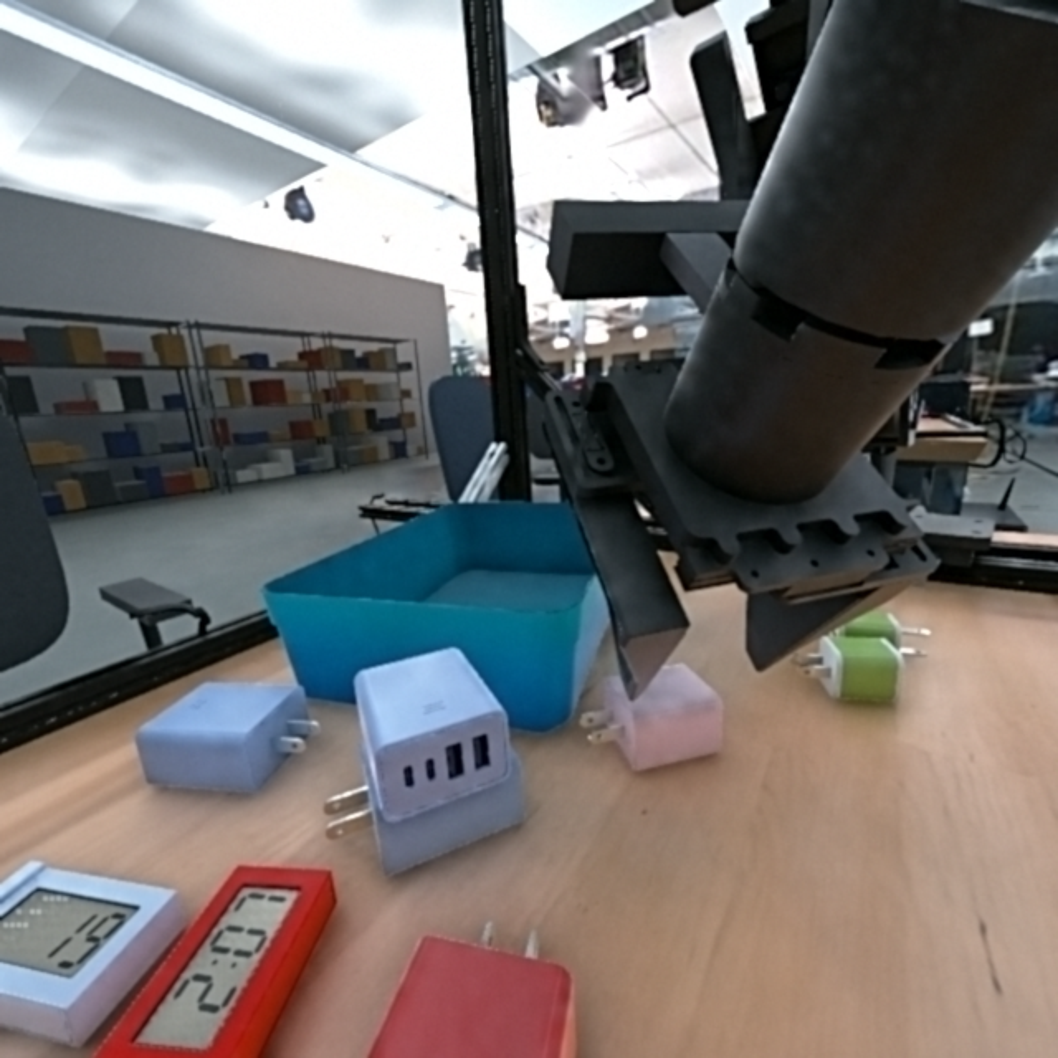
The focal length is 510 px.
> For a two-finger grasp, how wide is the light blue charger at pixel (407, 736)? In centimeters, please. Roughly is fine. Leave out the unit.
5
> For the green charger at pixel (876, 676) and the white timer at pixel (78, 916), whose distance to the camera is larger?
green charger
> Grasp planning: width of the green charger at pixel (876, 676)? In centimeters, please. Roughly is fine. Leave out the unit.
3
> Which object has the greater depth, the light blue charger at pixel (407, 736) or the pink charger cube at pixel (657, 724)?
pink charger cube
